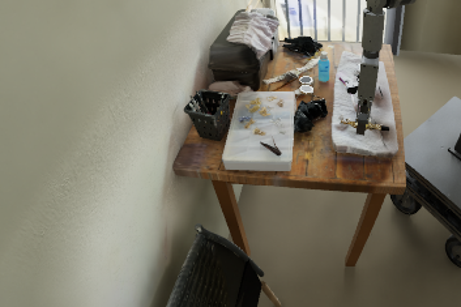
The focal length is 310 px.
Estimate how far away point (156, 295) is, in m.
0.763
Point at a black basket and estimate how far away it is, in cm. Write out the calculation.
Location: (218, 126)
Edge pixels: (203, 138), (210, 90)
Apparent size = √((210 - 203)² + (138 - 90)²) = 49 px
Physical size ≈ 14.5 cm
Distance from the camera = focal length · physical size / apparent size = 310 · 14.5 / 49 = 91.7 cm
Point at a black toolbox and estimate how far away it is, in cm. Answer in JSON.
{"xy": [227, 64], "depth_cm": 100.4}
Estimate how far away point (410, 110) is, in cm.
179.2
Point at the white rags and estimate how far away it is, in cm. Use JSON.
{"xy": [251, 33], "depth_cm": 98.1}
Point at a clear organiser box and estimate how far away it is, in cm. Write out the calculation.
Location: (239, 149)
Edge pixels: (228, 129), (293, 132)
Apparent size = √((293 - 228)² + (132 - 129)²) = 65 px
Physical size ≈ 18.2 cm
Distance from the camera = focal length · physical size / apparent size = 310 · 18.2 / 65 = 86.8 cm
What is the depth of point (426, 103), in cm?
180.4
